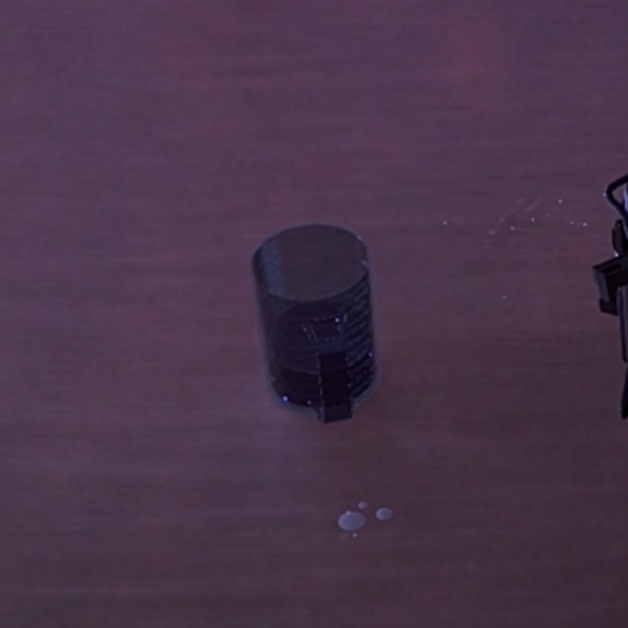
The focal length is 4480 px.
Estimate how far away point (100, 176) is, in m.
3.012
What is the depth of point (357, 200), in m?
2.982
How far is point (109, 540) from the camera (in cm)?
273.4
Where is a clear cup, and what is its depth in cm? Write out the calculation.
Location: (331, 379)
Endpoints: (305, 223), (330, 423)
Size in the image = √((330 − 305)² + (423 − 223)²) = 202 px
Physical size ≈ 12.9 cm
Depth = focal length × physical size ÷ size in the image = 4480 × 12.9 ÷ 202 = 286.1 cm
